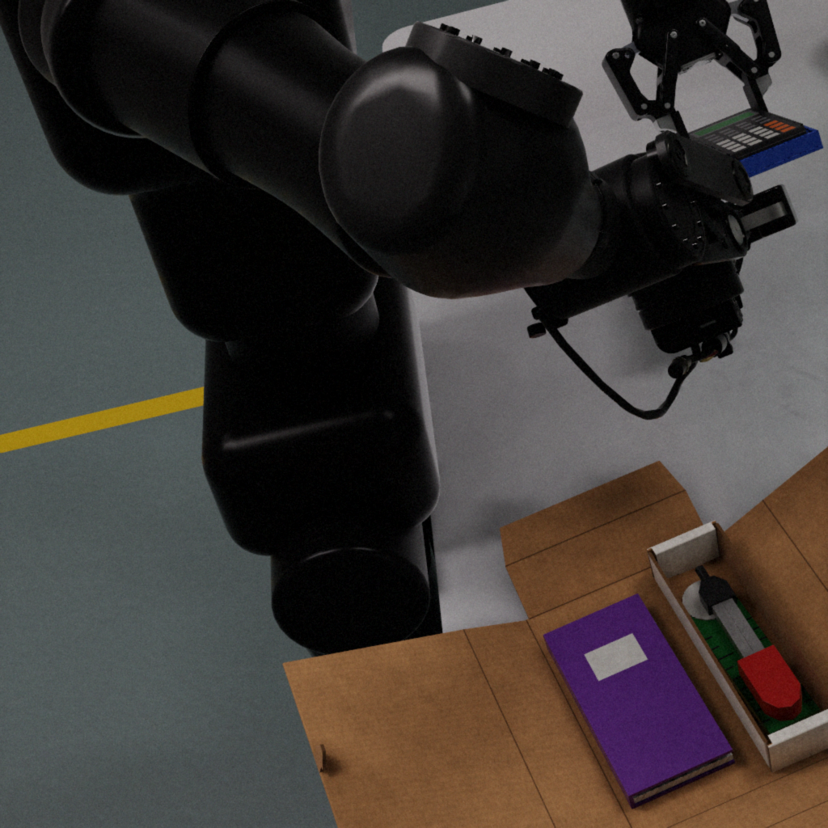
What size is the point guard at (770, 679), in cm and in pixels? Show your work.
True size ≈ 5.2 cm
Opposite edges: (753, 653), (794, 717)
Size in pixels = √((794 - 753)² + (717 - 653)²) = 76 px
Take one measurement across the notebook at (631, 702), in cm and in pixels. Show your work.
True size ≈ 7.8 cm
Opposite edges: (587, 726), (686, 674)
Size in pixels = √((686 - 587)² + (726 - 674)²) = 112 px
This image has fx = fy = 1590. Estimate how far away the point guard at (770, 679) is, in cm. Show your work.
Depth = focal length × true size / size in pixels = 1590 × 5.2 / 76 = 108.8 cm
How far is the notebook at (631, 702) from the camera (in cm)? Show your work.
Depth = focal length × true size / size in pixels = 1590 × 7.8 / 112 = 110.7 cm
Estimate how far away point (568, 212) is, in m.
0.652
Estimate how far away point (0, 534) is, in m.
2.518
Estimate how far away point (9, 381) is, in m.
2.791
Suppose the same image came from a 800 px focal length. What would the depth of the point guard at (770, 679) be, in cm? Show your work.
Depth = focal length × true size / size in pixels = 800 × 5.2 / 76 = 54.7 cm
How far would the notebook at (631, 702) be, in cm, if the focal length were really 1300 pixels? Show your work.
Depth = focal length × true size / size in pixels = 1300 × 7.8 / 112 = 90.5 cm
